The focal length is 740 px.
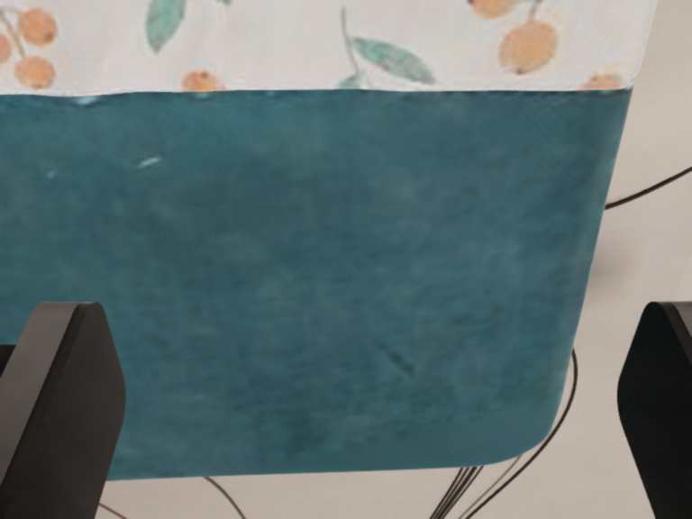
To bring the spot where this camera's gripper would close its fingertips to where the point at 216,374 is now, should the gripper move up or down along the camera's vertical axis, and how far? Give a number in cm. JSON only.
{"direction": "down", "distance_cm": 7.0}

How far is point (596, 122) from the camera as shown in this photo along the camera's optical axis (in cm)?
39.3

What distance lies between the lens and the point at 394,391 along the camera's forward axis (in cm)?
53.8

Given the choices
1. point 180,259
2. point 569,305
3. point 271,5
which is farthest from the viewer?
point 569,305

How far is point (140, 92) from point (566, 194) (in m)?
0.242

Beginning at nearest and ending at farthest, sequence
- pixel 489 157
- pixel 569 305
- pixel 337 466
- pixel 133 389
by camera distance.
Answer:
1. pixel 489 157
2. pixel 569 305
3. pixel 133 389
4. pixel 337 466

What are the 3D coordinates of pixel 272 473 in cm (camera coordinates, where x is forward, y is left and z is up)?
(60.4, 6.0, -17.6)

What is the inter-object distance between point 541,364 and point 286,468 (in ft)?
0.738

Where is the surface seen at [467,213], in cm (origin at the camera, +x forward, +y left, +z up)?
(43.2, -7.1, 2.7)

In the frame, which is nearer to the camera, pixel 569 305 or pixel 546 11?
pixel 546 11

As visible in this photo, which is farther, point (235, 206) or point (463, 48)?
point (235, 206)

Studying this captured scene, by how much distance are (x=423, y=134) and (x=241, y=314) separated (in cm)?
17.4

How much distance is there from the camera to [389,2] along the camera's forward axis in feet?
1.137

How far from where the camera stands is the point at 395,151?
403 millimetres

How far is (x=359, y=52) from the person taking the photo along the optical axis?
36.2cm

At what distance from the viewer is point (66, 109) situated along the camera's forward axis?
1.255ft

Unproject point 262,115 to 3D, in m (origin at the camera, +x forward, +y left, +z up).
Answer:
(0.387, 0.044, 0.076)

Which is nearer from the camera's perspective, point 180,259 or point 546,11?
point 546,11

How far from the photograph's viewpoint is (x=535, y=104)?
1.265 feet

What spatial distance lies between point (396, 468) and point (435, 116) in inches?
12.82

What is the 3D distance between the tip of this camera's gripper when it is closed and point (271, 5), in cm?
28.2

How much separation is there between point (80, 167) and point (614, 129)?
0.292 meters

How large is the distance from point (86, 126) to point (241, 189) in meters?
0.088

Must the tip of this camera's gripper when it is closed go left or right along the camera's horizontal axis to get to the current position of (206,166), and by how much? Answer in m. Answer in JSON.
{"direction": "left", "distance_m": 0.081}

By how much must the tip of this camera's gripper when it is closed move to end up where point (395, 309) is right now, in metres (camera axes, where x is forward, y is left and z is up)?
(0.383, -0.029, -0.021)

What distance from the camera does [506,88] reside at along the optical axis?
37.7 cm

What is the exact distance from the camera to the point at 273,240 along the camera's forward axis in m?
0.442
